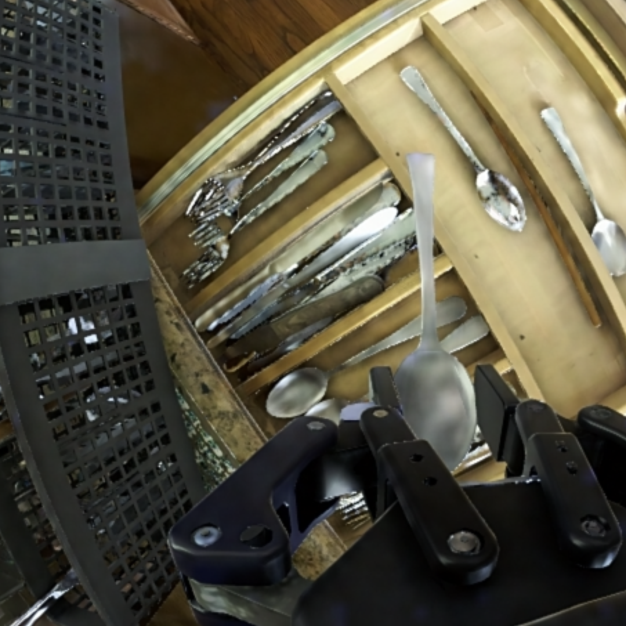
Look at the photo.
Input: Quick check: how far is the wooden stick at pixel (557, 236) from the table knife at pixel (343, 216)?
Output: 18.1cm.
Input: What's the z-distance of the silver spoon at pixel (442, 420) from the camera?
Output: 16.1cm.
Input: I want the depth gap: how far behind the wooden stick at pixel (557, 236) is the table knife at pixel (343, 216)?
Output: 5.3cm.
